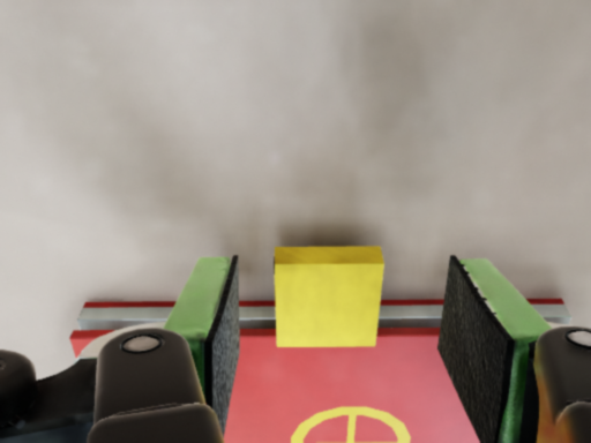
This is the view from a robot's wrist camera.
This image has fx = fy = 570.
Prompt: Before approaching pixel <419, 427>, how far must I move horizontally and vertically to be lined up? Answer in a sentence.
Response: To face pixel <419, 427> head-on, the hand should translate 0.025 metres right and 0.047 metres down.

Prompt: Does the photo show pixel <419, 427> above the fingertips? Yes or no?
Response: No.

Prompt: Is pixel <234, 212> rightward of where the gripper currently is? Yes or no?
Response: No

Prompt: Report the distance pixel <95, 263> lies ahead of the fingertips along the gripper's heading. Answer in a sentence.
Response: To be level with pixel <95, 263>, the gripper must still advance 0.021 metres.

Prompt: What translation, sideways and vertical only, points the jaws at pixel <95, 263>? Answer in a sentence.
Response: In its own frame, the gripper should go toward pixel <95, 263> by 0.059 metres left and 0.002 metres up.

